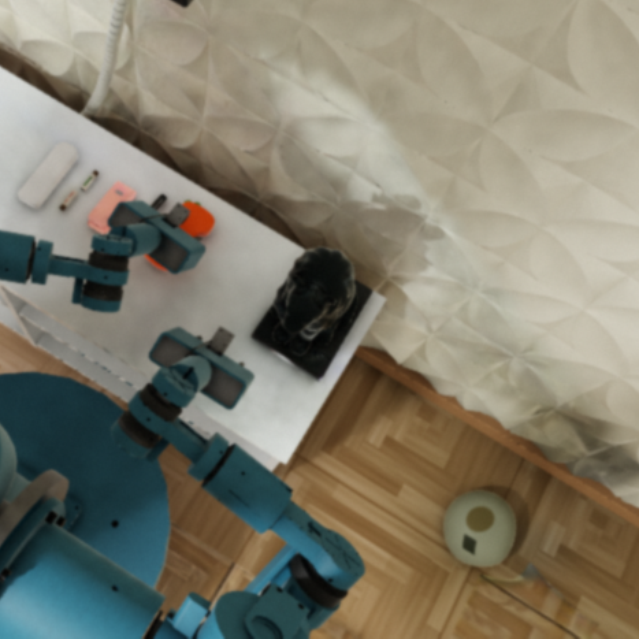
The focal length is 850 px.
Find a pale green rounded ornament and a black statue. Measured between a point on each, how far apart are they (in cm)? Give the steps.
Pale green rounded ornament: at (468, 517), depth ≈ 183.6 cm
Black statue: at (314, 282), depth ≈ 119.8 cm
Difference across the image ≈ 64.4 cm
Depth difference = 183.6 − 119.8 = 63.8 cm
Total distance = √(difference across the image² + depth difference²) = √(64.4² + 63.8²) = 90.7 cm
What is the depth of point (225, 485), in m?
1.030
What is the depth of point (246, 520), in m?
1.045
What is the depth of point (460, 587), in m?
1.862
